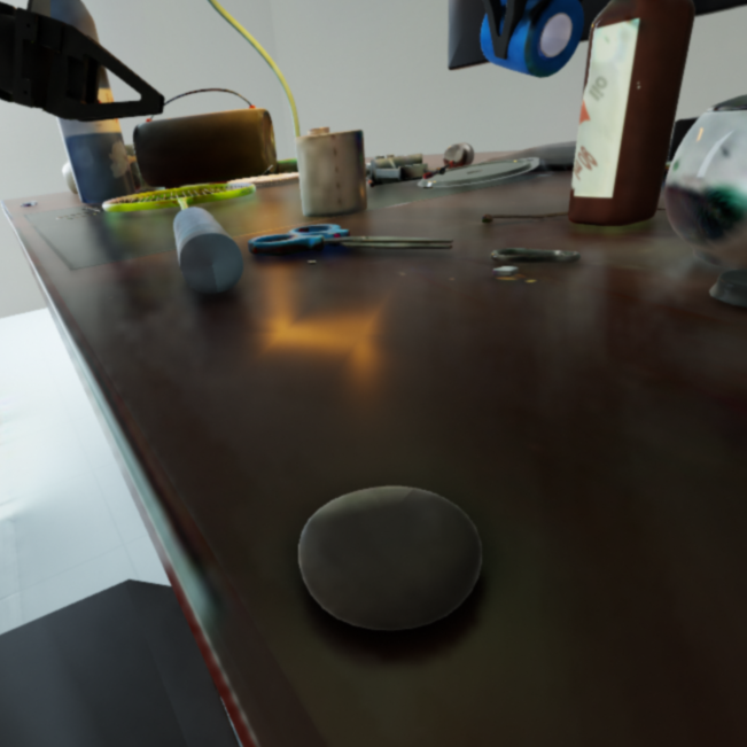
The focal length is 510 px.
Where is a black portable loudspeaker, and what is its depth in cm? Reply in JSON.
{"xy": [200, 158], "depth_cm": 95.0}
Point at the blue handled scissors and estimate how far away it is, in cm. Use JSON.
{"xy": [261, 243], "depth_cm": 31.3}
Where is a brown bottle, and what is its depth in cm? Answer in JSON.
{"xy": [628, 115], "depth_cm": 26.1}
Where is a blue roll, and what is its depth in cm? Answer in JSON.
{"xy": [536, 47], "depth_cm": 37.4}
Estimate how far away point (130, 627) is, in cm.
72.2
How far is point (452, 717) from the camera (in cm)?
6.1
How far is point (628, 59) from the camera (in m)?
0.252
